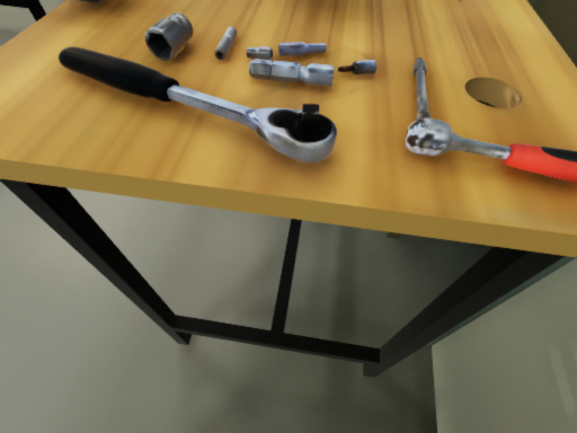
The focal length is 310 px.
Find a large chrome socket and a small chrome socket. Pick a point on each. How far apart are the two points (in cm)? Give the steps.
Large chrome socket: at (176, 38), depth ≈ 29.9 cm
Small chrome socket: at (250, 51), depth ≈ 31.2 cm
Difference in the image plane ≈ 7.1 cm
Depth difference = 31.2 - 29.9 = 1.3 cm
Total distance = sqrt(difference in the image plane^2 + depth difference^2) = sqrt(7.1^2 + 1.3^2) = 7.2 cm
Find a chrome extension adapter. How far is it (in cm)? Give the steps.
Position in the image: (282, 70)
Edge pixels: (249, 67), (333, 76)
Span in pixels = sqrt((333 - 249)^2 + (76 - 67)^2) = 84 px
Physical span ≈ 7.9 cm
Distance = focal length * physical span / span in pixels = 310 * 7.9 / 84 = 29.2 cm
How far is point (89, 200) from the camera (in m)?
1.139
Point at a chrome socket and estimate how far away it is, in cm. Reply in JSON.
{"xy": [225, 49], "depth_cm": 31.2}
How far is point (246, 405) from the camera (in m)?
0.773
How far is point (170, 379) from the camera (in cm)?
80.3
